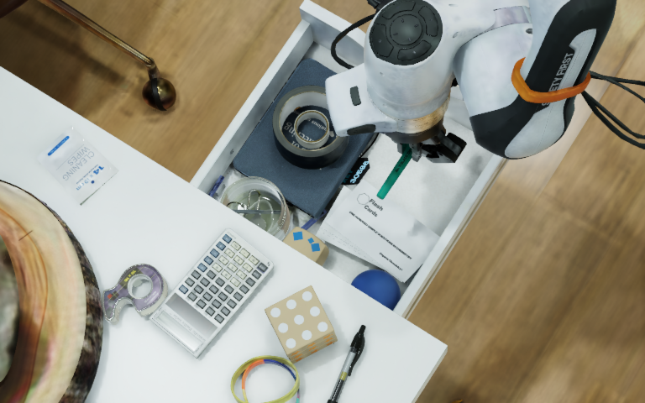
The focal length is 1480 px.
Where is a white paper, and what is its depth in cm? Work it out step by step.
Pixel: (393, 227)
Edge pixels: (366, 253), (401, 207)
Size in the image = sqrt((401 - 366)^2 + (253 - 207)^2) = 58 px
Real size ≈ 7.4 cm
Distance from the camera = focal length * real size / size in the image = 1480 * 7.4 / 58 = 188.8 cm
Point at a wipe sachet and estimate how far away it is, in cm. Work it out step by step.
Pixel: (60, 159)
Edge pixels: (58, 182), (94, 147)
Size in the image = sqrt((94 - 58)^2 + (182 - 147)^2) = 50 px
Real size ≈ 5.6 cm
Distance from the camera = focal length * real size / size in the image = 1480 * 5.6 / 50 = 165.8 cm
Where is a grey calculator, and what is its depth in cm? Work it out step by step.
Pixel: (198, 322)
Edge pixels: (173, 338), (251, 245)
Size in the image = sqrt((251 - 173)^2 + (338 - 245)^2) = 121 px
Real size ≈ 13.3 cm
Distance from the camera = focal length * real size / size in the image = 1480 * 13.3 / 121 = 162.7 cm
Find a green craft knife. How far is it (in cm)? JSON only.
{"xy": [389, 183], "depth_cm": 173.2}
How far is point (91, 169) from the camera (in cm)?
167.7
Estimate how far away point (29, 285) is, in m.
1.576
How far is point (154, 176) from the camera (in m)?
1.672
